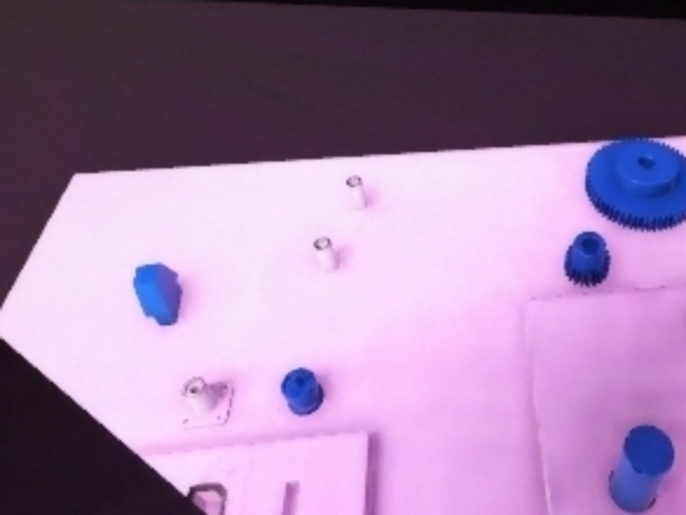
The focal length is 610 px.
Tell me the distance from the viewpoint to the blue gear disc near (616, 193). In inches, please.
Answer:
11.4 in
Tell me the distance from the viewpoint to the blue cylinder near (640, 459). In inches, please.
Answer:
7.0 in
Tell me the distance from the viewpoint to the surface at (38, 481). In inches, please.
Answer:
1.8 in
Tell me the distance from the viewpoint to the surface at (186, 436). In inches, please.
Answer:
11.0 in
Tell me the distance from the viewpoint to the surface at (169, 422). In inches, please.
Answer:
11.2 in
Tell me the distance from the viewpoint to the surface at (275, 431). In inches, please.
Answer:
10.7 in
